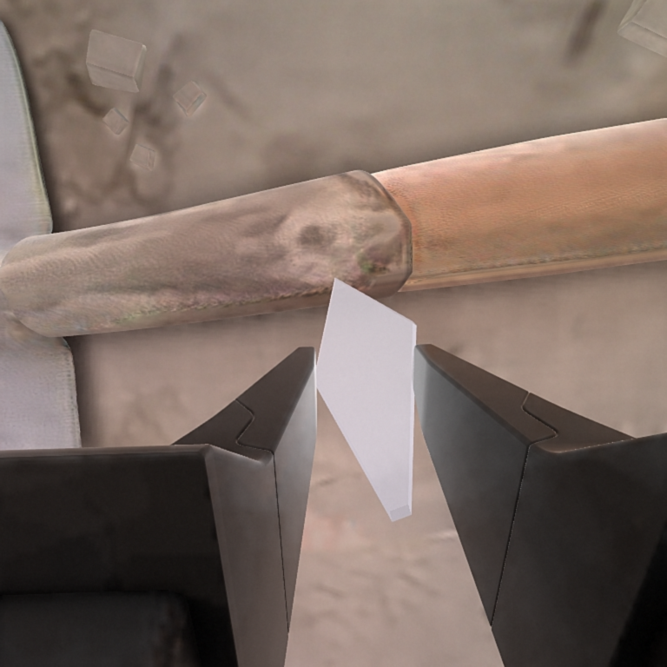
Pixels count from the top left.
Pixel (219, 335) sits 18 centimetres from the camera.
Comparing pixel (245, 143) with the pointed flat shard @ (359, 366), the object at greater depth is pixel (245, 143).
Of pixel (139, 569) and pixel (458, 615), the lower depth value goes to pixel (139, 569).
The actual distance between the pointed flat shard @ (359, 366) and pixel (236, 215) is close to 7 centimetres.
